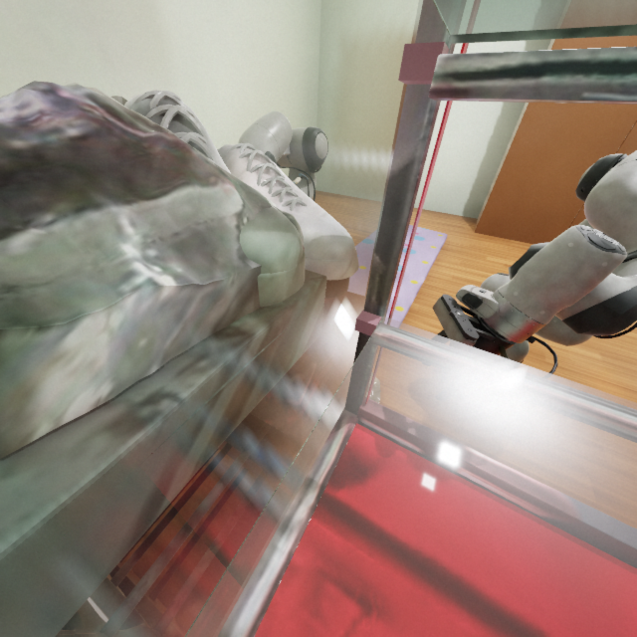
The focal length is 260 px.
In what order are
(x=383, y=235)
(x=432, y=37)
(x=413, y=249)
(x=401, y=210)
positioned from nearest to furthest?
(x=432, y=37)
(x=401, y=210)
(x=383, y=235)
(x=413, y=249)

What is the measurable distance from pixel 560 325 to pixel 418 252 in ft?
4.110

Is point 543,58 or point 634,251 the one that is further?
point 634,251

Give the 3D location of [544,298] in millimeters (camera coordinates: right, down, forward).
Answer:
(331, -30, 376)

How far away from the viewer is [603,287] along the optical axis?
0.396 m

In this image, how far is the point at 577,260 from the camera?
34.4cm

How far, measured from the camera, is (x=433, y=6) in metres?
0.201

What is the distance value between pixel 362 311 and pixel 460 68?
25.5 cm

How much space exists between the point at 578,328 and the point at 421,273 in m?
1.109

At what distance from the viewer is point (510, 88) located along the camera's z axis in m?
0.176

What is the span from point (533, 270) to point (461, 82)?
1.012 feet

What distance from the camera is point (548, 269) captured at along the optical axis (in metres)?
0.366

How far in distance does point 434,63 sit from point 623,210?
0.526m

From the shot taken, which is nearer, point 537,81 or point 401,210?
point 537,81

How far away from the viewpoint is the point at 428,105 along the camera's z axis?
0.762ft

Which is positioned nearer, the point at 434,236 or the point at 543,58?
the point at 543,58

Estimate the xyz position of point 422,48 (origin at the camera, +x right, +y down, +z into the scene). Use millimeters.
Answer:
(78, -202, 192)

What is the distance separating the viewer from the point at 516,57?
169 mm

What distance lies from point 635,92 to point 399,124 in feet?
0.511

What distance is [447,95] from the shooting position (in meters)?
0.193

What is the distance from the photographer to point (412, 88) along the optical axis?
0.760 feet

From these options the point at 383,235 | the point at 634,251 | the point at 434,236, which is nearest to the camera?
the point at 383,235

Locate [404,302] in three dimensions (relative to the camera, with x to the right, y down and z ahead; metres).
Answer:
(0.414, -0.079, 1.238)
